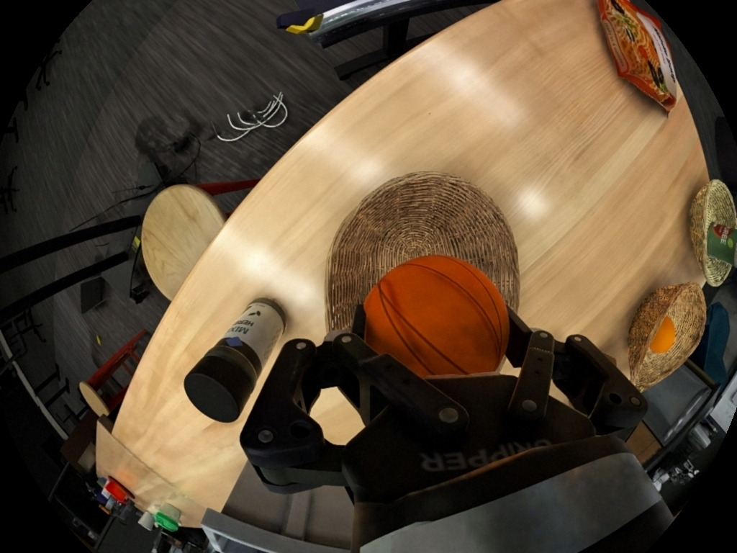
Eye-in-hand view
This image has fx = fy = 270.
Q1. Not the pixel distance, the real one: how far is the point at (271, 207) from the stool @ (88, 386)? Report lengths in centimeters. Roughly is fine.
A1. 187 cm

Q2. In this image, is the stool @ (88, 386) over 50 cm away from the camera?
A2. yes

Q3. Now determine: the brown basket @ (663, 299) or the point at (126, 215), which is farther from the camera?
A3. the point at (126, 215)

